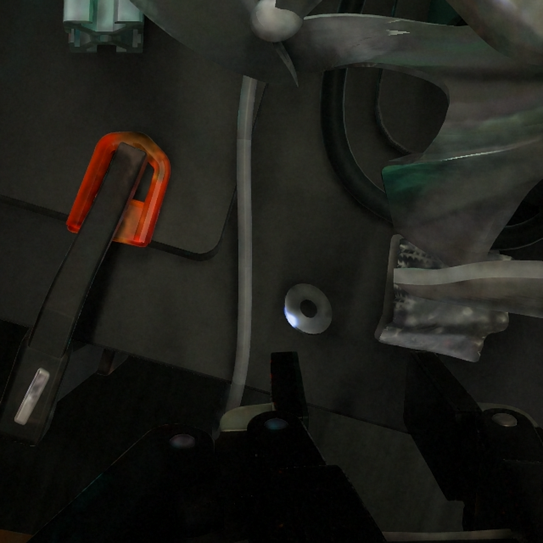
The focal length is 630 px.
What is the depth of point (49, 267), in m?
0.237
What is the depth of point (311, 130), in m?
0.241
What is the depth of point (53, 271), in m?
0.237
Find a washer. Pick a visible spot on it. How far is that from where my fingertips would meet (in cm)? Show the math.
Where the fingertips would meet: at (350, 384), depth ≈ 17.2 cm
Washer: at (317, 299), depth ≈ 23.9 cm
Forward = object depth - fingertip depth = 23.9 - 17.2 = 6.7 cm
Right of the fingertips ≈ -0.4 cm
Down from the fingertips ≈ -2.0 cm
Straight-line distance = sqrt(forward^2 + right^2 + down^2) = sqrt(6.7^2 + (-0.4)^2 + (-2.0)^2) = 7.0 cm
